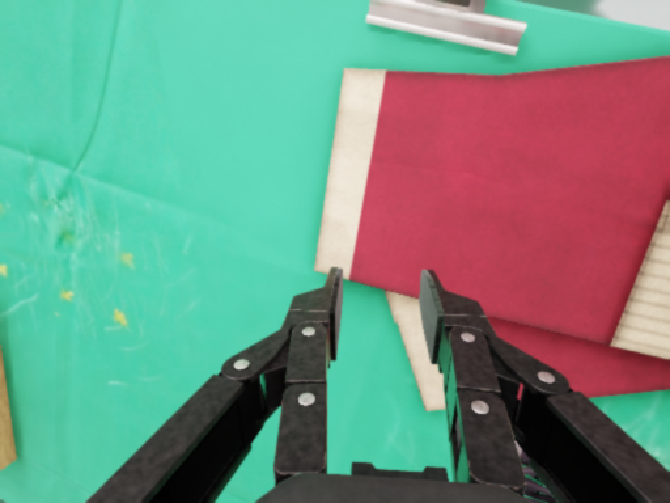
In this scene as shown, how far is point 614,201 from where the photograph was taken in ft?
0.61

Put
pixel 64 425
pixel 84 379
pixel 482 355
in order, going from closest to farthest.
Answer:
pixel 482 355 < pixel 84 379 < pixel 64 425

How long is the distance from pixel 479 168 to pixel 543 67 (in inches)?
2.14

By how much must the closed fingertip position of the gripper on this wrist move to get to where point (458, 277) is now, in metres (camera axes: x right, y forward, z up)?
(0.049, 0.051, -0.001)

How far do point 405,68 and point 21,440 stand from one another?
519 mm

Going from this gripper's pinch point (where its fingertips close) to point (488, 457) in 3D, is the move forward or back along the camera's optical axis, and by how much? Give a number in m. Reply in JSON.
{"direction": "back", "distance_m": 0.090}

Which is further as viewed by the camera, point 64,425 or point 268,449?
point 64,425

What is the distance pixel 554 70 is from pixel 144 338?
331mm

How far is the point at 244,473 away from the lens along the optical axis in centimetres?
32.7

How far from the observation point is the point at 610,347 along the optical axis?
8.23 inches

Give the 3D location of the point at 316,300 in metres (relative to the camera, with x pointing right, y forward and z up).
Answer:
(-0.007, 0.138, -0.017)

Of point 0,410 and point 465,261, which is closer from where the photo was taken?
point 465,261

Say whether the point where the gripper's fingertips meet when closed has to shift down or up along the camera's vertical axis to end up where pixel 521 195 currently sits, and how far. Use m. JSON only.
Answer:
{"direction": "up", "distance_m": 0.041}

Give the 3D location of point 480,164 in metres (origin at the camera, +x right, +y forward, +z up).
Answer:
(0.075, 0.204, 0.045)

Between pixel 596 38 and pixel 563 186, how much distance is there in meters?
0.07

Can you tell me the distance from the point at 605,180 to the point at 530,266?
5.3cm

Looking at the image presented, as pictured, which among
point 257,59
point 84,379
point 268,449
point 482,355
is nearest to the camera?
point 482,355

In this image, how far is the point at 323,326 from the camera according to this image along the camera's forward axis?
0.12 m

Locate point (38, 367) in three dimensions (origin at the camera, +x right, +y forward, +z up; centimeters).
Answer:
(-28.3, 37.7, -11.0)

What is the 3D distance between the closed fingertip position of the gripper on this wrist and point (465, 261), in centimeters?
7.1

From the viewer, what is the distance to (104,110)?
27.7 centimetres

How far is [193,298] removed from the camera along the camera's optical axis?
296 millimetres

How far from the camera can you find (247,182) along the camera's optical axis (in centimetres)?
25.6

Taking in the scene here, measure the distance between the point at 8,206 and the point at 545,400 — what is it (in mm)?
409

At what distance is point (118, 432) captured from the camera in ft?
1.20

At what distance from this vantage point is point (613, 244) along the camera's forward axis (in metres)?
0.19

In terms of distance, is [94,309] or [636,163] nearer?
[636,163]
